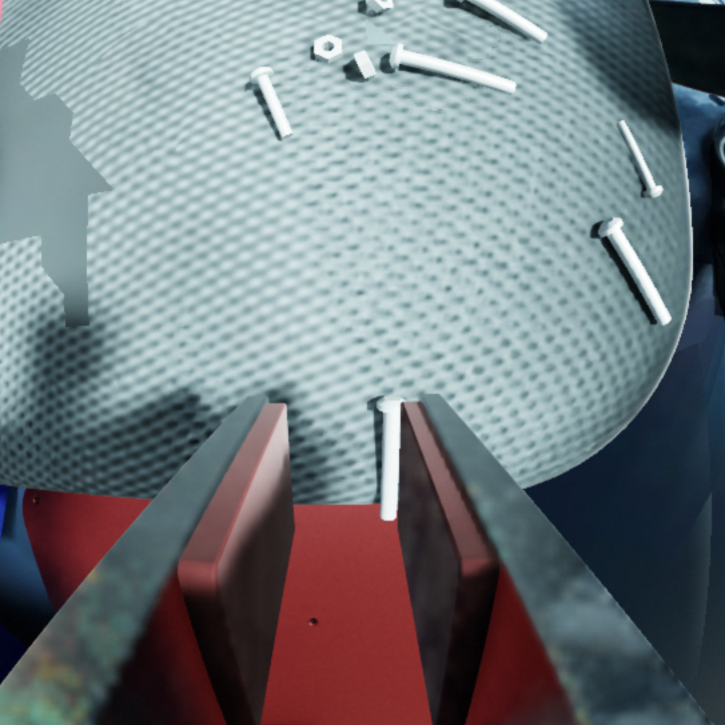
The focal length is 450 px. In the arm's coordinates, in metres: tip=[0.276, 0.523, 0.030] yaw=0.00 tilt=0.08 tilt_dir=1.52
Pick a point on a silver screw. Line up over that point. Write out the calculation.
Silver screw: pixel (493, 83)
Going straight down, the gripper lands at: (345, 403)
Offset right in the picture ≈ 0.041 m
Offset up in the picture ≈ 0.088 m
Picture right, in the arm's axes = (cos(yaw), sin(yaw)) = (cos(0.00), sin(0.00)) = (1.000, 0.000)
Picture up, in the arm's axes = (-sin(yaw), cos(yaw)) = (0.000, 1.000)
Move = offset right × picture right + offset up × picture up = 0.041 × (1.000, 0.000) + 0.088 × (0.000, 1.000) = (0.041, 0.088) m
Target = tip + move = (0.276, 0.523) + (0.041, 0.088) = (0.317, 0.611) m
Distance to move = √(0.041² + 0.088²) = 0.097 m
Lined up to begin with (within 0.02 m)? 0.097 ≥ 0.02, so no
